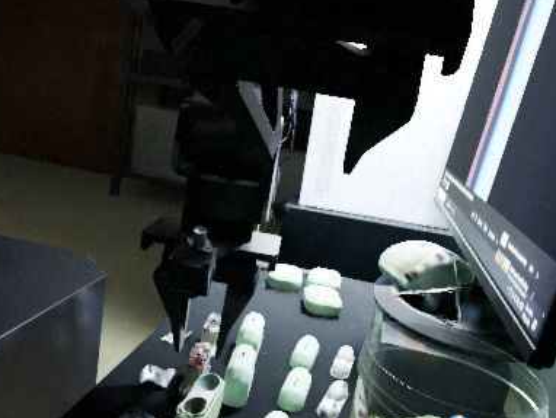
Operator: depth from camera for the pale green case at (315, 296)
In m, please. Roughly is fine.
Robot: Maybe 0.64 metres.
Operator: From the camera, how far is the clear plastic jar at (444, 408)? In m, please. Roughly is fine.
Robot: It's 0.31 metres away.
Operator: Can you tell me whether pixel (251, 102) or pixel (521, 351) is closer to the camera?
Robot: The closer one is pixel (251, 102).
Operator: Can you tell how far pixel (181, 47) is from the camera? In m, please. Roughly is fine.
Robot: It's 0.58 metres away.
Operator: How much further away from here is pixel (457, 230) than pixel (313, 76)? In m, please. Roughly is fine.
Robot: It's 0.35 metres farther away.
